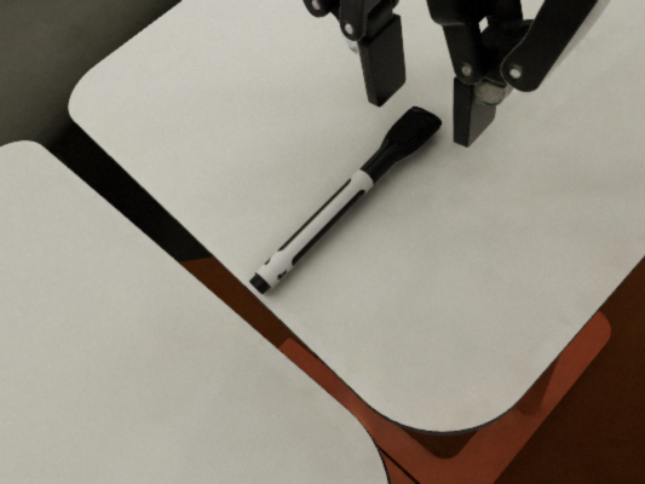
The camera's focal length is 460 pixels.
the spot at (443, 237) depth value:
206 mm
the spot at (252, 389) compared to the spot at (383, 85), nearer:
The spot at (252, 389)
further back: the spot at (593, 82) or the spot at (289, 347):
The spot at (289, 347)
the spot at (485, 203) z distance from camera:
210 mm
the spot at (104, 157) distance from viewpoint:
1269 mm
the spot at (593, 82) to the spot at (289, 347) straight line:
711 mm
